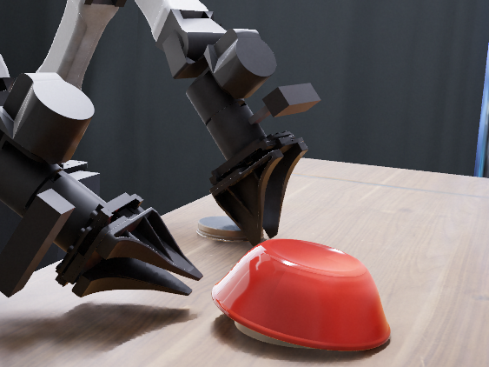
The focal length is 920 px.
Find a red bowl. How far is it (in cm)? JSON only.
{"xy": [320, 287], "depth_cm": 76.2}
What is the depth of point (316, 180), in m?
1.605
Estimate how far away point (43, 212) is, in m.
0.722
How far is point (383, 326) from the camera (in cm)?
79.8
